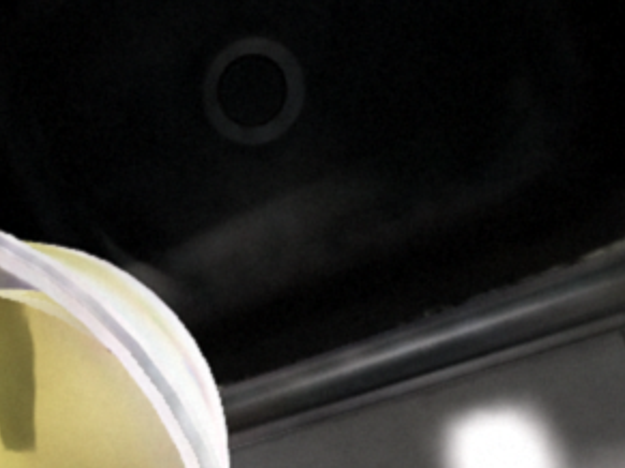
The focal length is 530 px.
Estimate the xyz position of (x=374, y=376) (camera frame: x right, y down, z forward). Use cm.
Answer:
(2.7, 7.5, 28.6)

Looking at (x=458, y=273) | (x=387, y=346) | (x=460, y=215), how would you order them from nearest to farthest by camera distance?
(x=387, y=346), (x=458, y=273), (x=460, y=215)

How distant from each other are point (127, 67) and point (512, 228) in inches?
11.21

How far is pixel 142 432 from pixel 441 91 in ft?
1.133

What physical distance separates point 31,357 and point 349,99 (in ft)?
1.097

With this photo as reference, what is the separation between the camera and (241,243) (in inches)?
16.15

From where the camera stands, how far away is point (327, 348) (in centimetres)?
30.1

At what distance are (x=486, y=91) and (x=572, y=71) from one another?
0.047 meters

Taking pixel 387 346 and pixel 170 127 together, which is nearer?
pixel 387 346

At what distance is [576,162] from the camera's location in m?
0.372

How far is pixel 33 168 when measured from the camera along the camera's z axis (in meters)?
0.399

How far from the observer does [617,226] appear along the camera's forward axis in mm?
299

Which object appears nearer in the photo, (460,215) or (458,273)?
(458,273)

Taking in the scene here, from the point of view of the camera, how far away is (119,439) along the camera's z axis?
8.9cm

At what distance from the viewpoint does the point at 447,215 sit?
1.295 feet

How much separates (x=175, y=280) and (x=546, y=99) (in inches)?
11.12

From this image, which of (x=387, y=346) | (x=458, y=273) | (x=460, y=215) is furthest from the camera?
(x=460, y=215)

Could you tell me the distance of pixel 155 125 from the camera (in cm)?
39.8

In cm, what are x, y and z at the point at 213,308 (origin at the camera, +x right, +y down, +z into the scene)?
(-8.2, 5.9, 41.3)

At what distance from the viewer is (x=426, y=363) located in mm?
282

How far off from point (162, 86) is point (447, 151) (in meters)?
0.208

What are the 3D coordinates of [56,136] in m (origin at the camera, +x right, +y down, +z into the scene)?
(-0.208, -0.079, 0.399)
